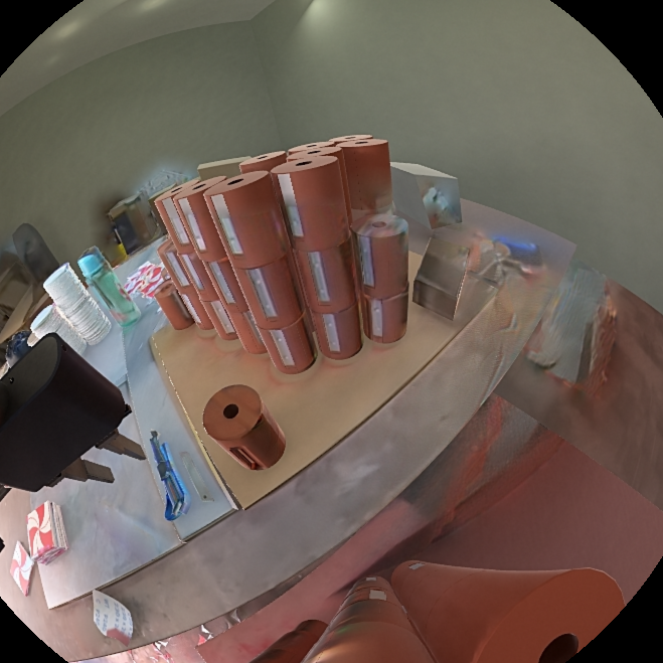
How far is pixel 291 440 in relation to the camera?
374mm

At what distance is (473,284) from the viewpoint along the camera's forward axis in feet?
1.82

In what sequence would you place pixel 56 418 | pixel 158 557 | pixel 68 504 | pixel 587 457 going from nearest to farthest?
1. pixel 56 418
2. pixel 158 557
3. pixel 68 504
4. pixel 587 457

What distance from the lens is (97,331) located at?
61.5cm

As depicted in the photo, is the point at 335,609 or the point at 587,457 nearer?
the point at 335,609

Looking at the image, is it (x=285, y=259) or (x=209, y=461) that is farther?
(x=209, y=461)

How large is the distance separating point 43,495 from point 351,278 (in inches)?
30.22

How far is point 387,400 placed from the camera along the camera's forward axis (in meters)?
0.40

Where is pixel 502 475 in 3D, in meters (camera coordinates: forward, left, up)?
(0.489, -0.382, -0.313)

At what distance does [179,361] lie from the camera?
0.52m

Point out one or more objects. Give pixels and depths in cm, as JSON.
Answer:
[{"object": "green bottle", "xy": [119, 308], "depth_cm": 60.0}, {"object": "brown slotted cylinder", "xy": [257, 437], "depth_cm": 29.9}, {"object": "pale slab", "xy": [169, 422], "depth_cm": 41.8}, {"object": "reddish-brown cylinder", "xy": [328, 271], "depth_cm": 34.4}]

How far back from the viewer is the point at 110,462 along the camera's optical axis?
36.4cm

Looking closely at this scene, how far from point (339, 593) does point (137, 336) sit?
751mm

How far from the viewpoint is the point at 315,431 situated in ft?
1.25

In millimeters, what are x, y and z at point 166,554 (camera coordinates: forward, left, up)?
(264, 232, -321)

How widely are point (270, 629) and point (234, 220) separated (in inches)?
27.70

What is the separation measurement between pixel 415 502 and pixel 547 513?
0.32m

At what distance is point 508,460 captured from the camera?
1.669 ft
